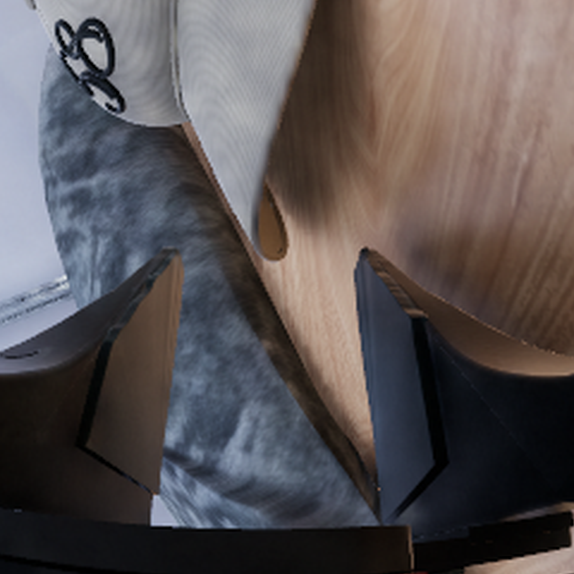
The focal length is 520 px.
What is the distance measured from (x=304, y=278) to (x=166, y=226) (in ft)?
0.497

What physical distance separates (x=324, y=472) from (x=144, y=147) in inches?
11.85

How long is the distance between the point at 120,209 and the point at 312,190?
24.3 centimetres

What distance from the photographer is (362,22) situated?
119mm

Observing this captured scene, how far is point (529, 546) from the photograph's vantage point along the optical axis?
0.071 metres

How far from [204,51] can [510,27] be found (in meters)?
0.098

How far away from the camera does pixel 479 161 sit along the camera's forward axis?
10.1 centimetres

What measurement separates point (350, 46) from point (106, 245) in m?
0.313

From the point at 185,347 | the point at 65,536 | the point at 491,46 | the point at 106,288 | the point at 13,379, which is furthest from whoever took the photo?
the point at 106,288

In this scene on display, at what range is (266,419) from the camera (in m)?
0.302

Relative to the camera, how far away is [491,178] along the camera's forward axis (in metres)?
0.099

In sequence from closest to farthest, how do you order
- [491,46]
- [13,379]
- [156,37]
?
[13,379] < [491,46] < [156,37]

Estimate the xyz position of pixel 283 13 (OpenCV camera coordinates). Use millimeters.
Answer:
(-1, -65, 112)

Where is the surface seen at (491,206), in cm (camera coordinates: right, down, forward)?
(4.3, -1.7, 10.3)

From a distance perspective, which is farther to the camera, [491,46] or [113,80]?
[113,80]

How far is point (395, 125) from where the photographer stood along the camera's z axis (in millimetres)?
126

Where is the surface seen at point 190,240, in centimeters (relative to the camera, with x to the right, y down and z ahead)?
(-6.9, -3.3, 36.3)

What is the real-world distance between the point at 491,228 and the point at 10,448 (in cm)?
9.8

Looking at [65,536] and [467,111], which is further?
[467,111]

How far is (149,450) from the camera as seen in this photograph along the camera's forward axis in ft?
0.370

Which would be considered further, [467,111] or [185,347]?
[185,347]

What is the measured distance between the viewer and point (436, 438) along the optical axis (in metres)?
0.084

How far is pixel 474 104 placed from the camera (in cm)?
9.5
